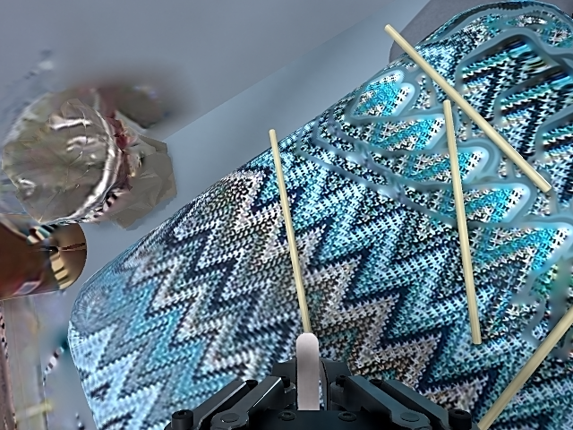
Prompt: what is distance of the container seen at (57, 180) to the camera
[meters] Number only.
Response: 0.777

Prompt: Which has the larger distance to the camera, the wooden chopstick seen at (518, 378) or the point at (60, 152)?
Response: point at (60, 152)

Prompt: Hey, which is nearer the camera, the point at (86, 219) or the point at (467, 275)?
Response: point at (467, 275)

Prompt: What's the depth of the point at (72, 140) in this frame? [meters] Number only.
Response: 0.767

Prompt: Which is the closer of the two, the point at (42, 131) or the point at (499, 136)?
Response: point at (499, 136)

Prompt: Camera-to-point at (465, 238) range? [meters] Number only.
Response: 0.300

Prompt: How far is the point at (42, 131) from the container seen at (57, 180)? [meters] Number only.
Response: 0.105

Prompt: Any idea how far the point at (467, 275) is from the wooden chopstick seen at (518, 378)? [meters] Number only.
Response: 0.079

